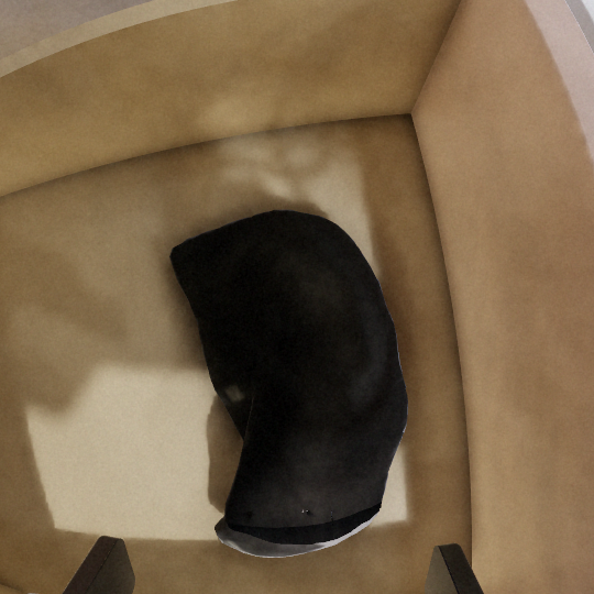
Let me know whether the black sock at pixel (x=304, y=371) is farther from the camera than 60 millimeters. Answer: Yes.
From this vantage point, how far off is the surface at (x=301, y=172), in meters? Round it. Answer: 0.21 meters.
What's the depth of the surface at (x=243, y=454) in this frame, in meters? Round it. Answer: 0.17 meters.
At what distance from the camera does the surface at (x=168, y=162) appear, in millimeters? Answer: 218 millimeters.
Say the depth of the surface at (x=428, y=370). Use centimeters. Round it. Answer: 21 centimeters.
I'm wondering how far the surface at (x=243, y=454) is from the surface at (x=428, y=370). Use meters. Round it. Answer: 0.11 meters.
